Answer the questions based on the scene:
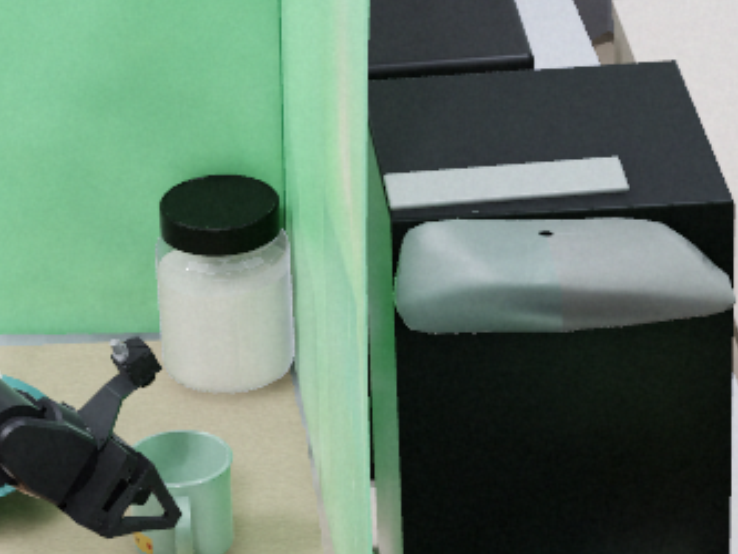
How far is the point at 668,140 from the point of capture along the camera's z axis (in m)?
2.702

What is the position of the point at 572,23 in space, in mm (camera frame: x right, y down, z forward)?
(216, -268, 3896)

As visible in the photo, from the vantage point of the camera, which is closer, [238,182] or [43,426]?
[43,426]

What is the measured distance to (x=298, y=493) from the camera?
3083 millimetres

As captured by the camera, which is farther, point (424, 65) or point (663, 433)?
point (424, 65)

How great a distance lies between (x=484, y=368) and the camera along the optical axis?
8.756ft

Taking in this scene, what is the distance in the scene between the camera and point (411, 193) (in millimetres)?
2629

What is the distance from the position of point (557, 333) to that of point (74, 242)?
2.482 ft

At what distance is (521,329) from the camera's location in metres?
2.618

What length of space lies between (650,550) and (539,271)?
0.887 feet

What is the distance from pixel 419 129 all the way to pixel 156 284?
634mm

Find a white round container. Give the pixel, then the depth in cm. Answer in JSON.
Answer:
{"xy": [247, 313], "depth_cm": 319.3}

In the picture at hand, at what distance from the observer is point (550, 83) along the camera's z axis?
279.5 centimetres

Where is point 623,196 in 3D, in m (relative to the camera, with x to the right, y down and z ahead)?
(0.182, -0.058, 2.627)

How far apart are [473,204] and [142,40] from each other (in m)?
0.656

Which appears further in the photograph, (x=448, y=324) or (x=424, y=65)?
(x=424, y=65)

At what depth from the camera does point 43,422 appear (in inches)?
105.94

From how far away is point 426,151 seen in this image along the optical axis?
270.0cm
